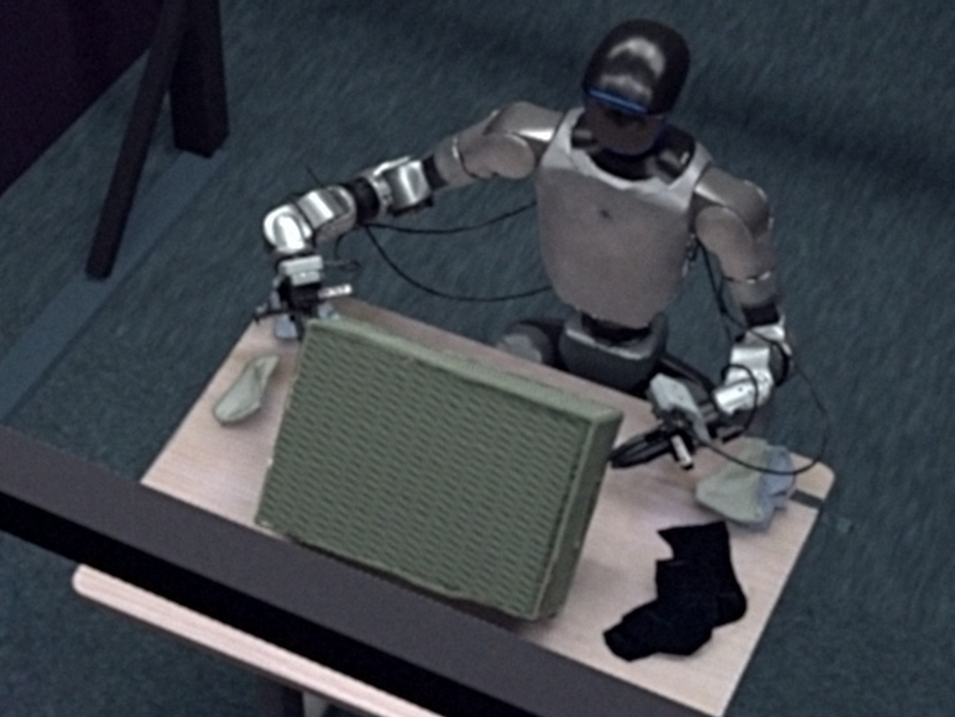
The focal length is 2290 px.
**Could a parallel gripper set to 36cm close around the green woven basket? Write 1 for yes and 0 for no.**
1

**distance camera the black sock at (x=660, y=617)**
278cm.

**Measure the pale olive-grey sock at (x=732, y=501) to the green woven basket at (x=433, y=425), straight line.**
43cm.

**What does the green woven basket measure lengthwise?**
39cm.

